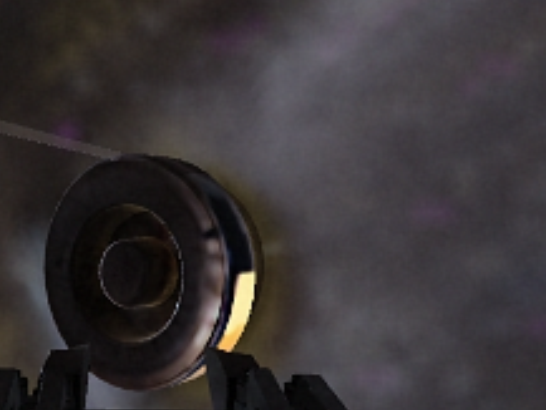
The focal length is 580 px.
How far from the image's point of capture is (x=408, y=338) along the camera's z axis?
0.30 meters

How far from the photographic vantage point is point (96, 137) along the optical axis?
0.39 meters

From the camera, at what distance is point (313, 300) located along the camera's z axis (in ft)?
1.06

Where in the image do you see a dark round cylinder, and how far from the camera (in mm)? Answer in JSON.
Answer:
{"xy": [154, 288], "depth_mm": 330}

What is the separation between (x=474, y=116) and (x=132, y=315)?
22.0 cm

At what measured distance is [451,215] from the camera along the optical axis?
11.01 inches

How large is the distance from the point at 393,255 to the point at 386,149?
50 millimetres

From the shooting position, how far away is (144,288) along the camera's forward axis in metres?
0.33

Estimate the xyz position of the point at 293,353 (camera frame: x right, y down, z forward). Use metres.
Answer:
(0.009, 0.083, 0.324)

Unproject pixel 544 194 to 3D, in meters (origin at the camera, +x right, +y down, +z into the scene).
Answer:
(0.097, -0.001, 0.251)

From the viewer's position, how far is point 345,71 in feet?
1.01

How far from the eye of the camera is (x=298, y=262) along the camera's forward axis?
328 mm

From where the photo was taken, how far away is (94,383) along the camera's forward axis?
37.9 cm

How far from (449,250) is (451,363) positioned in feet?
0.17

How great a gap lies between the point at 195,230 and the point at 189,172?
0.115 feet
